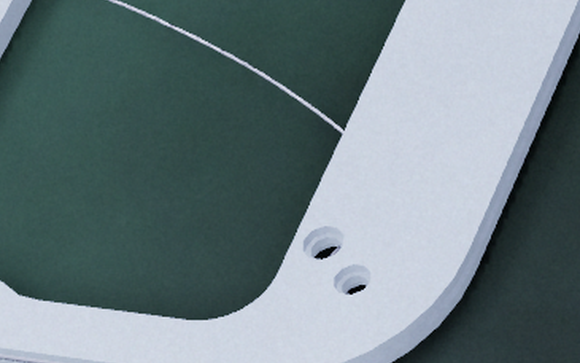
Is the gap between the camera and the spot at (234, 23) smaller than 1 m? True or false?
True

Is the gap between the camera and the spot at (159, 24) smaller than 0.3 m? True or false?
False

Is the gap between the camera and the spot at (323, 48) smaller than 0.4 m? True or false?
False

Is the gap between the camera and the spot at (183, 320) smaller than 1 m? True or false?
True

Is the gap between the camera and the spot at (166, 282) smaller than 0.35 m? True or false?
False

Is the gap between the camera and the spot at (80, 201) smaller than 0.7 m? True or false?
True

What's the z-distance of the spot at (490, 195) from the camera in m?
0.537 m.

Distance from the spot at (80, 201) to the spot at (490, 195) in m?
~0.056 m

